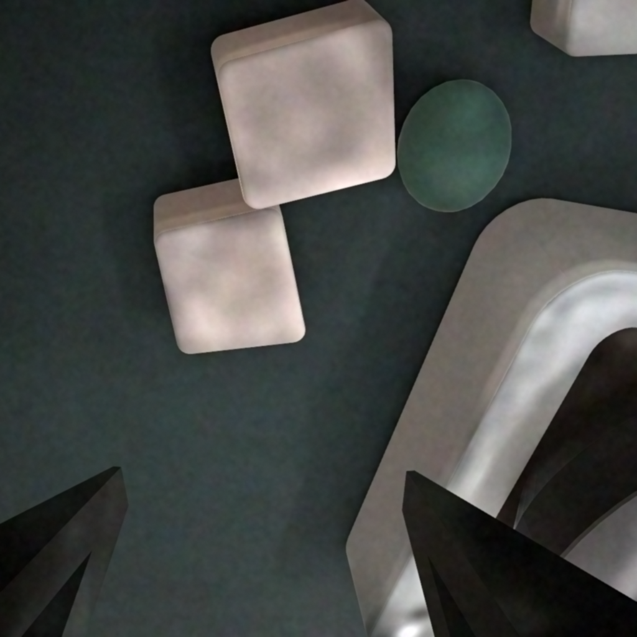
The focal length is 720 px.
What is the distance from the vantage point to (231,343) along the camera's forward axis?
0.674 ft

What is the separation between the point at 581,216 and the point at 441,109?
0.064 metres

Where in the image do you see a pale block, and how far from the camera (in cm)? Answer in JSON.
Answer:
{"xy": [333, 134], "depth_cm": 17.4}

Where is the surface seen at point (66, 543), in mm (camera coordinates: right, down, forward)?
(-39, 35, 111)

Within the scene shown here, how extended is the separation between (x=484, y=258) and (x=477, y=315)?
1.8cm

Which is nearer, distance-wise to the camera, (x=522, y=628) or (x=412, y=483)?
(x=522, y=628)

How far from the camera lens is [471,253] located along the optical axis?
22.7cm

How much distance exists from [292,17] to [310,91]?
23mm

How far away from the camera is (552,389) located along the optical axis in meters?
0.208

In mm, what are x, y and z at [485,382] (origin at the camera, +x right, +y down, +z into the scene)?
(49, 19, 211)

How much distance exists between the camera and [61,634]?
0.112 m

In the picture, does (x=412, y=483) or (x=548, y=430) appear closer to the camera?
(x=412, y=483)

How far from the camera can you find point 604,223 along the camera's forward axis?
21.4 cm

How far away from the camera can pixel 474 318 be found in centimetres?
22.1

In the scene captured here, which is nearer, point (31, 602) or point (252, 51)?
point (31, 602)

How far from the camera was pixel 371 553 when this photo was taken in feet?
0.909

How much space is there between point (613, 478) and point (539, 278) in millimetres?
57

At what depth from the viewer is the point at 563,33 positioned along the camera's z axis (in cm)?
17.2
